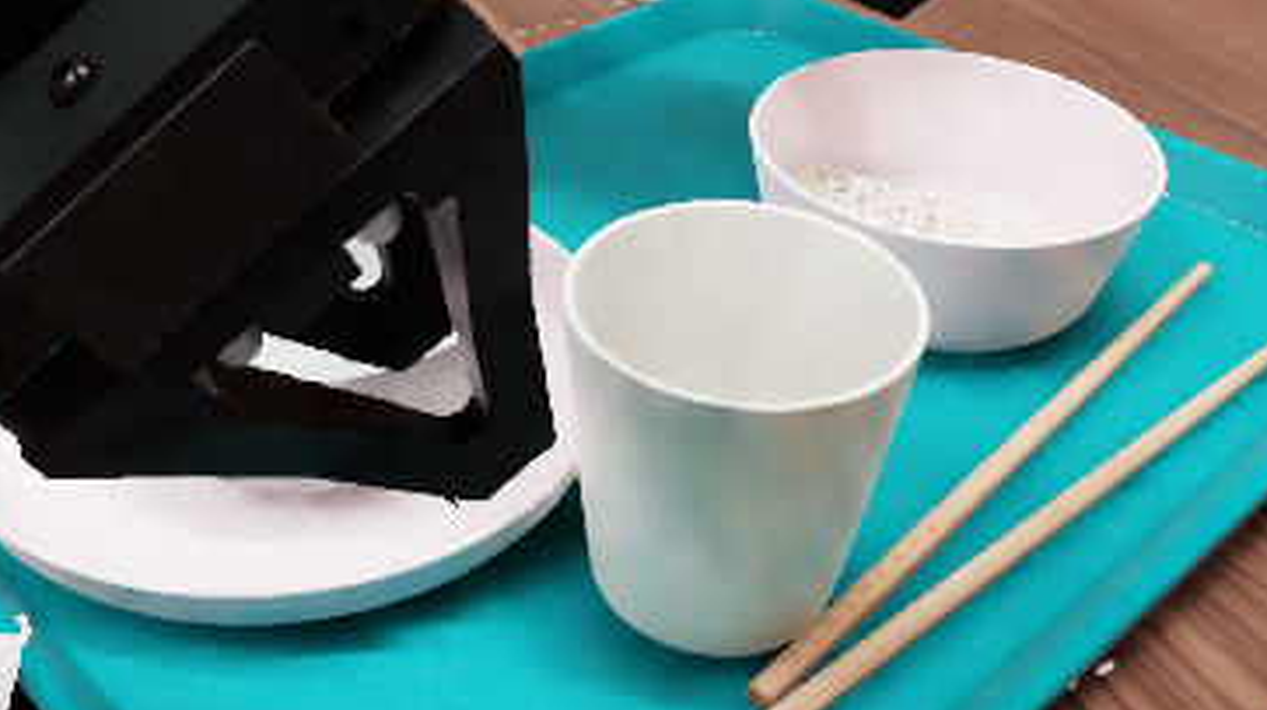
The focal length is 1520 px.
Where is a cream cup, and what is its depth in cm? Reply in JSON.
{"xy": [729, 341], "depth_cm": 36.7}
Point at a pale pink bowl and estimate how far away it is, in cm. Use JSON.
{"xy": [1027, 127], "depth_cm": 49.2}
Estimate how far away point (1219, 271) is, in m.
0.479
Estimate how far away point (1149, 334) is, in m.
0.445
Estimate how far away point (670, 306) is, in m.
0.361
